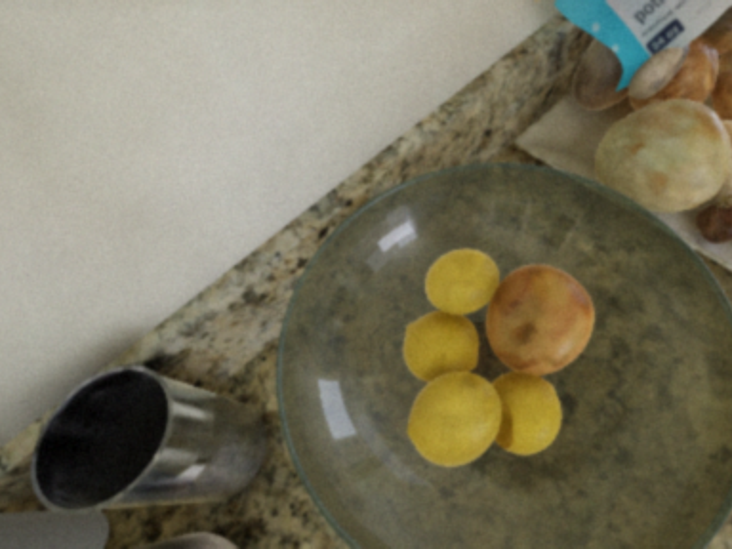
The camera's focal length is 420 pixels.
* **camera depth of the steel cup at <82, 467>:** 295 mm
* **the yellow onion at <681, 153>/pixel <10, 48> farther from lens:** The yellow onion at <681, 153>
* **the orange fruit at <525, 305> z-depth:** 290 mm
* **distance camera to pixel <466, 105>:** 363 mm
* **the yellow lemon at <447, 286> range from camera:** 314 mm
